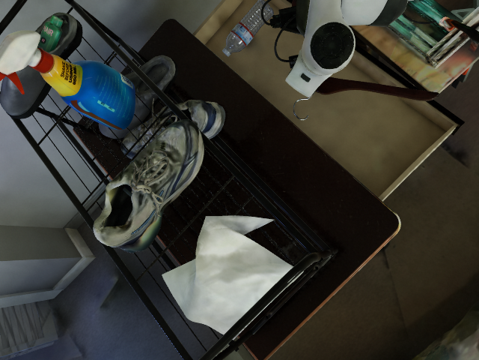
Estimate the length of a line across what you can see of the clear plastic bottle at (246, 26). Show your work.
Actual size ≈ 6.1 cm
Opposite edges: (240, 21), (255, 34)
Apparent size = sqrt((255 - 240)^2 + (34 - 21)^2) = 20 px
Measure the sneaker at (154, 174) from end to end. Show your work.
Actual size ≈ 25.9 cm
Opposite edges: (108, 245), (191, 120)
Apparent size = sqrt((191 - 108)^2 + (245 - 120)^2) = 150 px
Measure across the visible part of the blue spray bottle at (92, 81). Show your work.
Actual size ≈ 10.1 cm
Opposite edges: (77, 112), (102, 63)
Apparent size = sqrt((102 - 77)^2 + (112 - 63)^2) = 55 px
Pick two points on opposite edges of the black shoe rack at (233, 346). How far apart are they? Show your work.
Actual size ≈ 35.2 cm
Opposite edges: (152, 316), (271, 189)
Apparent size = sqrt((271 - 152)^2 + (316 - 189)^2) = 174 px
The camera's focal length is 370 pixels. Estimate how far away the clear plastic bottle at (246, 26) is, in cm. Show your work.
Distance from the camera = focal length * actual size / apparent size = 370 * 6.1 / 20 = 112.8 cm
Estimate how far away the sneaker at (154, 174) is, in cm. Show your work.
Distance from the camera = focal length * actual size / apparent size = 370 * 25.9 / 150 = 63.9 cm
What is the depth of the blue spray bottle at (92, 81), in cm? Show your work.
Distance from the camera = focal length * actual size / apparent size = 370 * 10.1 / 55 = 67.9 cm
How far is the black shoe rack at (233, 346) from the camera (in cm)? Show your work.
Distance from the camera = focal length * actual size / apparent size = 370 * 35.2 / 174 = 74.9 cm
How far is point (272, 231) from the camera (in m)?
0.95
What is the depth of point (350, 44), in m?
0.59
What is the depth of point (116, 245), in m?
0.65
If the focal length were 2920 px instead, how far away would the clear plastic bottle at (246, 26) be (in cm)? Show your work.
Distance from the camera = focal length * actual size / apparent size = 2920 * 6.1 / 20 = 890.6 cm
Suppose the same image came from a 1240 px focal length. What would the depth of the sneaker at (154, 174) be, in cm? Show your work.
Distance from the camera = focal length * actual size / apparent size = 1240 * 25.9 / 150 = 214.1 cm
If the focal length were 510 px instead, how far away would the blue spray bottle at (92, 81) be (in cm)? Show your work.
Distance from the camera = focal length * actual size / apparent size = 510 * 10.1 / 55 = 93.7 cm
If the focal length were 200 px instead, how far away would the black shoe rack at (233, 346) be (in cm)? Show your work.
Distance from the camera = focal length * actual size / apparent size = 200 * 35.2 / 174 = 40.5 cm
